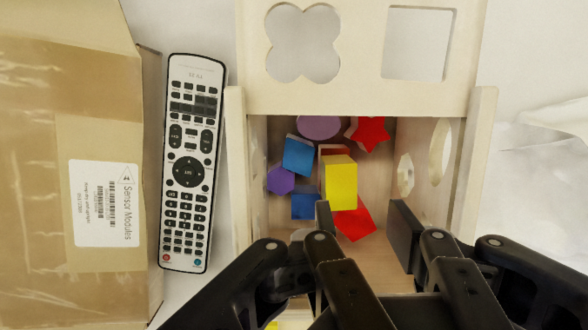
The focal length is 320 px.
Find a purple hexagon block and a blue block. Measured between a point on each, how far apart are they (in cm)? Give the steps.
Purple hexagon block: pixel (285, 185), depth ≈ 27.4 cm
Blue block: pixel (300, 157), depth ≈ 26.2 cm
Gap across the image ≈ 2.6 cm
Depth gap = 27.4 - 26.2 = 1.2 cm
Straight-line distance = sqrt(gap across the image^2 + depth gap^2) = sqrt(2.6^2 + 1.2^2) = 2.9 cm
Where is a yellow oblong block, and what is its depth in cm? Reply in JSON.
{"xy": [339, 181], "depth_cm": 23.6}
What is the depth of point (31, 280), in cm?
27.3
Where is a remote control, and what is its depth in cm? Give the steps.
Position in the image: (202, 139)
Edges: (181, 272), (199, 54)
Apparent span = sqrt((199 - 181)^2 + (272 - 54)^2) = 219 px
Physical span ≈ 20.5 cm
Depth = focal length * physical span / apparent span = 320 * 20.5 / 219 = 30.0 cm
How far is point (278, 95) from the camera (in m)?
0.171
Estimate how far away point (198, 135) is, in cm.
28.3
